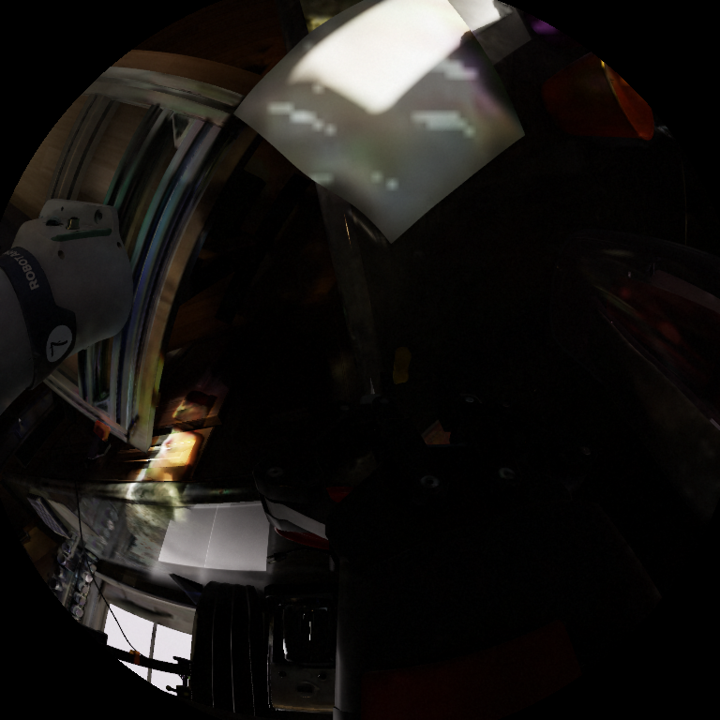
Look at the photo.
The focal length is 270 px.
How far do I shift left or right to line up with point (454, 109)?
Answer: About 3.3 cm to the right, I think.
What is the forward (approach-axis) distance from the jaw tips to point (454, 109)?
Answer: Point (454, 109): 1.7 cm.
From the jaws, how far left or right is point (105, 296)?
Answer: 28.2 cm to the left, approximately.
